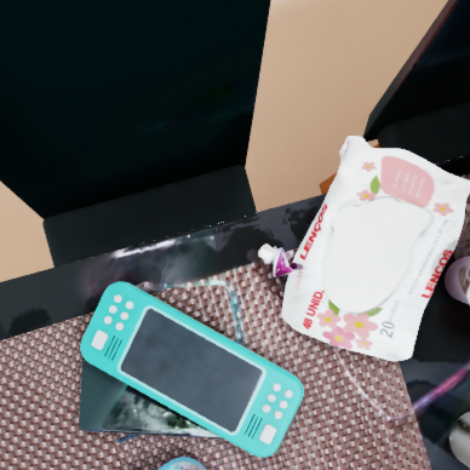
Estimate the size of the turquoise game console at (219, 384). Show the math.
True span ≈ 22.0 cm
Edge pixels: (93, 314), (289, 423)
Span in pixels = √((289 - 93)² + (423 - 314)²) = 224 px
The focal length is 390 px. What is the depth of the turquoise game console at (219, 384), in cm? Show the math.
Depth = focal length · true span / span in pixels = 390 · 22.0 / 224 = 38.3 cm
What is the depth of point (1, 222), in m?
1.206
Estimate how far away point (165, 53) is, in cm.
46.7
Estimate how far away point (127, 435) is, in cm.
41.4
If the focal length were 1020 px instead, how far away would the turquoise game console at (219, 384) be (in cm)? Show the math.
Depth = focal length · true span / span in pixels = 1020 · 22.0 / 224 = 100.2 cm
